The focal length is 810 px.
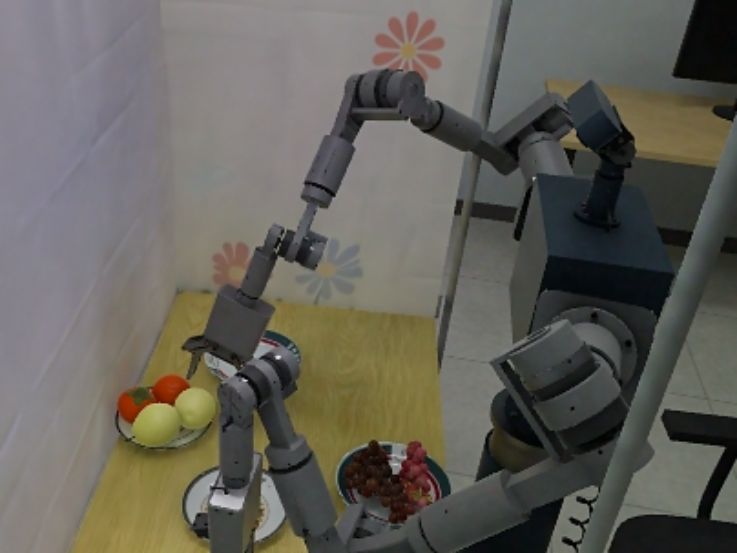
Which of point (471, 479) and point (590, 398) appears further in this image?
point (471, 479)

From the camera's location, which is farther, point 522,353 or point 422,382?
point 422,382

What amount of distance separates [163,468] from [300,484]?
0.562m

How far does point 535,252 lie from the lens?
1.204 m

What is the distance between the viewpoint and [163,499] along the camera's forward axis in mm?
1336

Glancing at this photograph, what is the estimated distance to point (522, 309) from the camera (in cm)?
124.0

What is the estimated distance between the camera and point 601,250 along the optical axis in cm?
111.7

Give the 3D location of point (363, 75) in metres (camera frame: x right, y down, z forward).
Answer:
(-0.008, -0.325, 1.325)

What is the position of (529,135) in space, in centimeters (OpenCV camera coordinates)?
(29.0, -25.4, 150.6)

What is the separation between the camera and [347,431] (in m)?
1.534

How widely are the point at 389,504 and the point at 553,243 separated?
0.507 metres

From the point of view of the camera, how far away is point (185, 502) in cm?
131.5

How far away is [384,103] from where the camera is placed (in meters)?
1.295

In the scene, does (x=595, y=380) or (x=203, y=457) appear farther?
(x=203, y=457)

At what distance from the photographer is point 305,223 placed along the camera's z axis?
4.256ft

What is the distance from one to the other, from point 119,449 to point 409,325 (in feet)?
2.367

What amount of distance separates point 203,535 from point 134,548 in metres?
0.304
